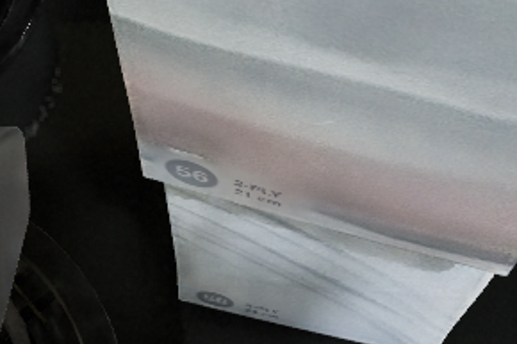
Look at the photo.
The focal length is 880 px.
> Which one is closer to the fingertips here, the surface at <195, 22> or the surface at <175, 91>? Reply in plain English.
Of the two candidates, the surface at <195, 22> and the surface at <175, 91>, the one nearest the TCP is the surface at <195, 22>.
